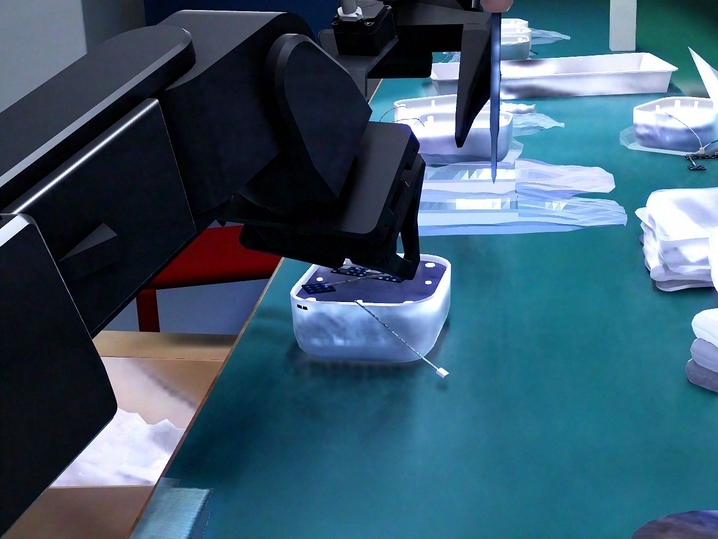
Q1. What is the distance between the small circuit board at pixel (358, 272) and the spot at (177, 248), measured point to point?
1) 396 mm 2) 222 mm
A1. 2

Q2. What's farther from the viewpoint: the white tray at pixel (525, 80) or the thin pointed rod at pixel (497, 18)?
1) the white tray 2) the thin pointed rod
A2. 1

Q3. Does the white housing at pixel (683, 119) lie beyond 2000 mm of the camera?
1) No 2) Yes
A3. 1

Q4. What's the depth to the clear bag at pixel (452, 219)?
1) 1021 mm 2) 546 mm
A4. 1

